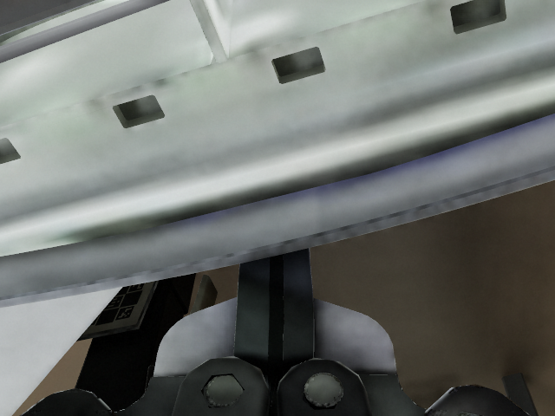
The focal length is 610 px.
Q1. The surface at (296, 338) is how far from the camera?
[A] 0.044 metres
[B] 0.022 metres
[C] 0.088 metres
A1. [C]

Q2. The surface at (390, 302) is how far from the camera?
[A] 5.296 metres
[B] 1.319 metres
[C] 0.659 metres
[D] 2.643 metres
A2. [B]

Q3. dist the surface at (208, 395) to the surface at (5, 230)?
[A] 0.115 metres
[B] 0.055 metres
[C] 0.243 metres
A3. [B]

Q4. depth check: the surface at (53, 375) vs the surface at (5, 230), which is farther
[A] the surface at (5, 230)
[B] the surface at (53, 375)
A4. [B]

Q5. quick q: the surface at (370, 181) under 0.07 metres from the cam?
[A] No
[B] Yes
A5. [A]

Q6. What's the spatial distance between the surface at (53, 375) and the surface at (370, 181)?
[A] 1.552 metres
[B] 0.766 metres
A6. [A]

